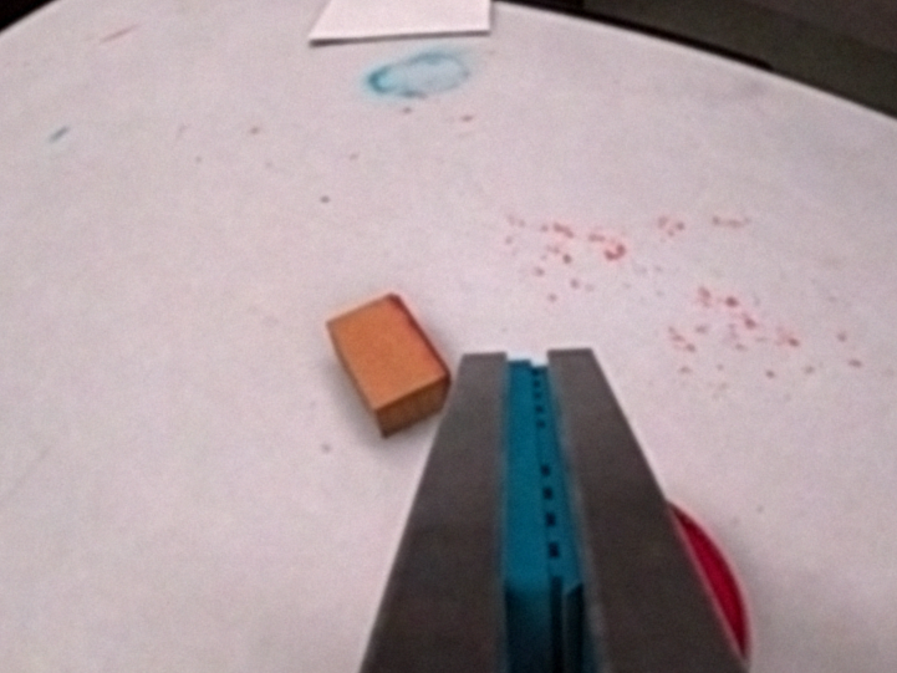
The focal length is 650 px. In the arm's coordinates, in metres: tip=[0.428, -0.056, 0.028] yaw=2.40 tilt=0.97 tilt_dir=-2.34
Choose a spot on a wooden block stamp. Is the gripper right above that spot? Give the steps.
Wooden block stamp: at (371, 340)
Where the gripper would land: (525, 580)
Error right in the image: about -0.040 m
Error up in the image: about 0.068 m
Image right, in the arm's axes = (cos(yaw), sin(yaw)) = (cos(2.40), sin(2.40)) = (-0.737, 0.675)
Image up, in the arm's axes = (-sin(yaw), cos(yaw)) = (-0.675, -0.737)
Move = error right * image right + error up * image up = -0.040 * (-0.737, 0.675) + 0.068 * (-0.675, -0.737) = (-0.016, -0.077) m
Goal = tip + move = (0.428, -0.056) + (-0.016, -0.077) = (0.412, -0.133) m
Length of the move = sqrt((-0.016)^2 + (-0.077)^2) = 0.079 m
Lined up (within 0.02 m)? 0.079 >= 0.02, so no
